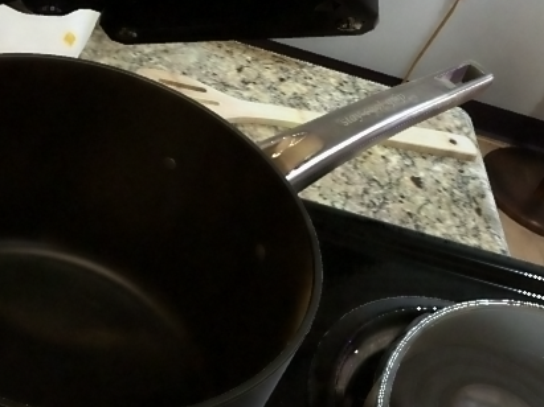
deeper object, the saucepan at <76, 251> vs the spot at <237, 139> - The saucepan at <76, 251>.
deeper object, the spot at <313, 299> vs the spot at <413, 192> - The spot at <413, 192>.
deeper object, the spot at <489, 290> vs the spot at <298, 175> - The spot at <489, 290>.
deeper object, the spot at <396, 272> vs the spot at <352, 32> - The spot at <396, 272>.
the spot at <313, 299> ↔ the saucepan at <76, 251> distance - 16.6 cm.
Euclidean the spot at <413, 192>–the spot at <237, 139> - 36.1 cm.
